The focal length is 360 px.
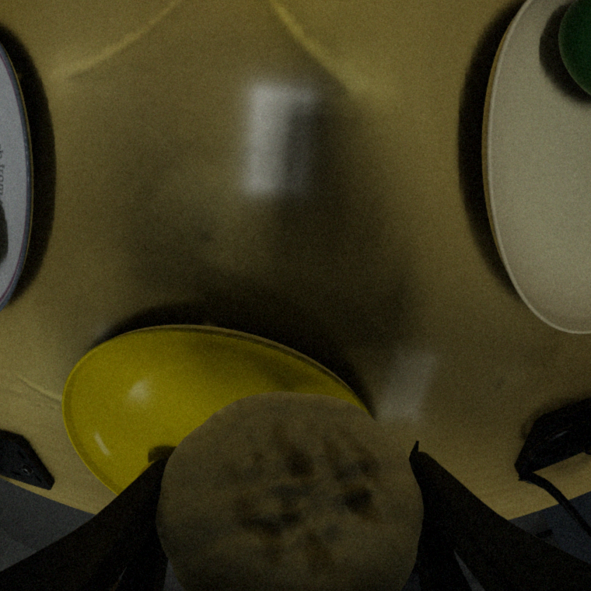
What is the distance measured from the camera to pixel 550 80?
0.406 ft

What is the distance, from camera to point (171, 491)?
68 millimetres

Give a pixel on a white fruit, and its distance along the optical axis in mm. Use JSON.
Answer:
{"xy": [233, 506], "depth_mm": 60}

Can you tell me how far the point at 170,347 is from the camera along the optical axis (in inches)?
7.11

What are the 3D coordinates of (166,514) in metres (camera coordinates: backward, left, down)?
(-0.065, 0.027, 0.049)

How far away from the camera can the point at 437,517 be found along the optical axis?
69mm

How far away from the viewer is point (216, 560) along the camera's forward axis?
0.176 ft

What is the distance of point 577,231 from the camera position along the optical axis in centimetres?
15.9

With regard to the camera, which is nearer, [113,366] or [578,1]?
[578,1]

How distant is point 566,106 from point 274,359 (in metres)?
0.206

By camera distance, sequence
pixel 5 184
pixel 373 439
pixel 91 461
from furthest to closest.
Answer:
pixel 91 461
pixel 5 184
pixel 373 439

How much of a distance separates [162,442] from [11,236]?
162mm

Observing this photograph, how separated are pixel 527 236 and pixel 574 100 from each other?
0.081 meters

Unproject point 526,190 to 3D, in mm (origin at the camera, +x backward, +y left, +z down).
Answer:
(-149, -117, -49)

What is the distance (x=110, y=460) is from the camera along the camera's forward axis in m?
0.220

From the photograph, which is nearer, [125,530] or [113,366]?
[125,530]

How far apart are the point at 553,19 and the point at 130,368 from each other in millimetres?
297

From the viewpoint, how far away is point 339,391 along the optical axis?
0.184 metres
